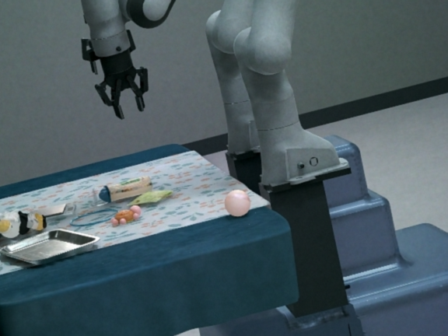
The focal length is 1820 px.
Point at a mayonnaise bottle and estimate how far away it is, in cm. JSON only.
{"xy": [117, 190], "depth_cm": 482.2}
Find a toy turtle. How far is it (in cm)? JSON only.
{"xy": [131, 213], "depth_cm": 456.5}
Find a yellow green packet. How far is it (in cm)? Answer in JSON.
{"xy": [139, 200], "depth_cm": 473.9}
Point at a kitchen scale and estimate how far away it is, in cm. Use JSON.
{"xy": [60, 210], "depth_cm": 481.1}
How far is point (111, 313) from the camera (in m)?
4.085
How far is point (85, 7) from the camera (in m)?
4.370
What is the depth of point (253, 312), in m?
4.144
